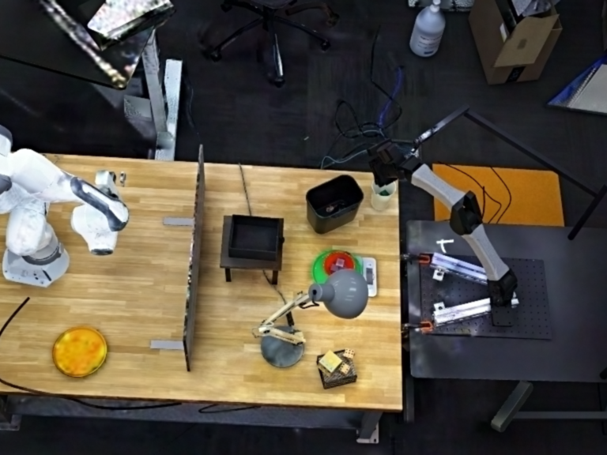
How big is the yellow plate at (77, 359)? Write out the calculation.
Physical span ≈ 17.6 cm
Edges: (52, 351), (106, 351)
Span in the image = 106 − 52 = 54 px
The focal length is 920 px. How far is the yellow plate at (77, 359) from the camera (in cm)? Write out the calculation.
Distance = focal length × physical span ÷ span in the image = 920 × 17.6 ÷ 54 = 299.9 cm
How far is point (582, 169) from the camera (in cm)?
439.8
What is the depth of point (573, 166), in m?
4.402
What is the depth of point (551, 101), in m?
4.543
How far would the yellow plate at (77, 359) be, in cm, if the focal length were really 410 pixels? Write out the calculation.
Distance = focal length × physical span ÷ span in the image = 410 × 17.6 ÷ 54 = 133.6 cm
